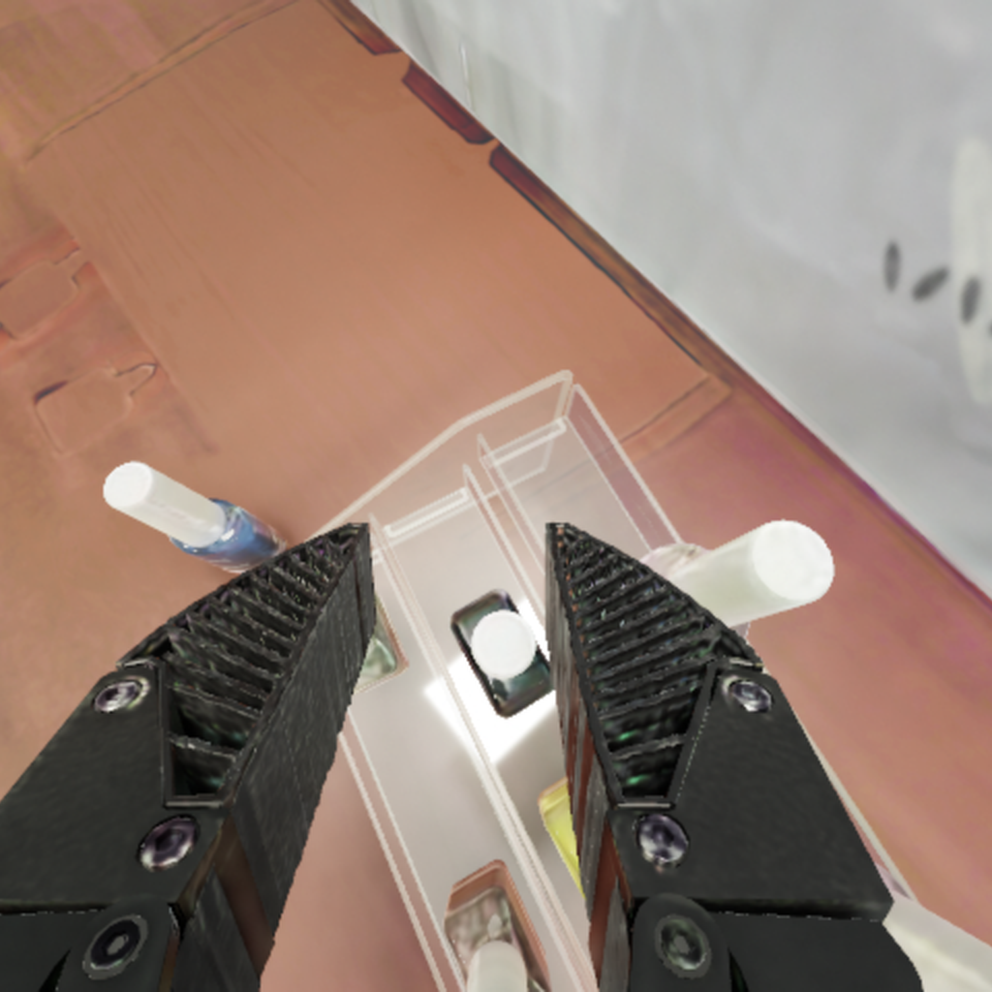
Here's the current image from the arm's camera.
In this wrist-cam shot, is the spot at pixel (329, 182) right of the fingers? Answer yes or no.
No
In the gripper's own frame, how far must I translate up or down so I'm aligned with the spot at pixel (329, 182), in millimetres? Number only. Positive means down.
-90
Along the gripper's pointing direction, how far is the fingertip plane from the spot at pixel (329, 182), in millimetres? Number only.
260
